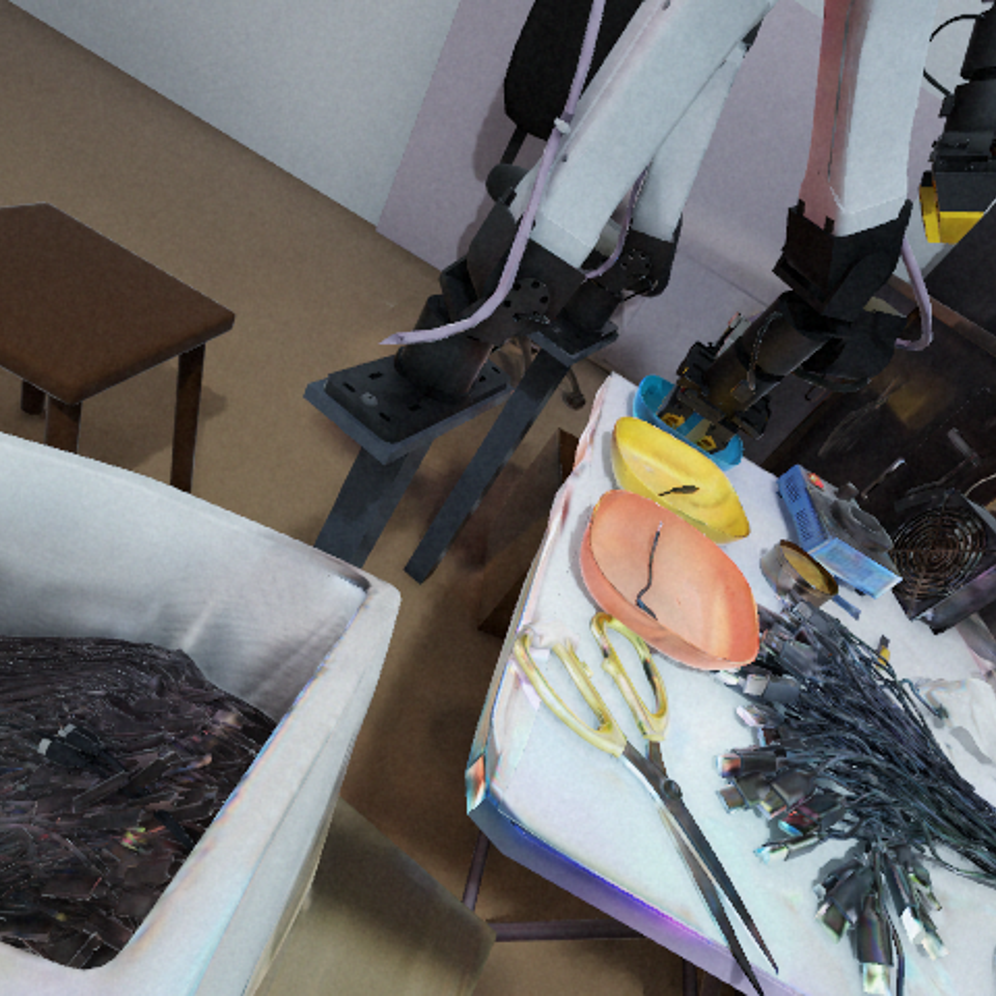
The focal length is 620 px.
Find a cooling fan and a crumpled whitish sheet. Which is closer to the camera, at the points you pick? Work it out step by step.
Cooling fan: pixel (934, 567), depth ≈ 67.0 cm
Crumpled whitish sheet: pixel (974, 712), depth ≈ 52.4 cm
Depths: 52.4 < 67.0
Closer: crumpled whitish sheet
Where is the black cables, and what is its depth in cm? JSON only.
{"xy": [152, 681], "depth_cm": 42.7}
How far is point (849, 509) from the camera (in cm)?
65.3
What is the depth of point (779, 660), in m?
0.415
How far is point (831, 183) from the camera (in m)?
0.448
